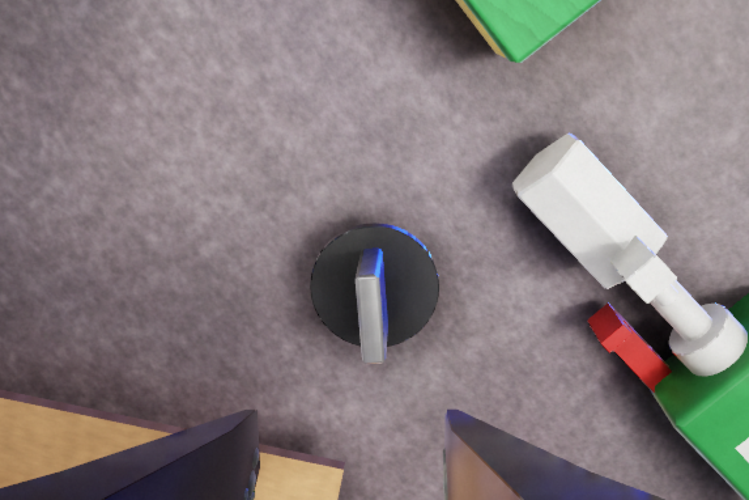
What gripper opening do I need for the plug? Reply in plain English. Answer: A gripper closing on the plug needs an opening of about 3.0 cm.
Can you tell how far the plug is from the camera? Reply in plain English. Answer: Along the camera's viewing axis, the plug is 17.2 cm out.
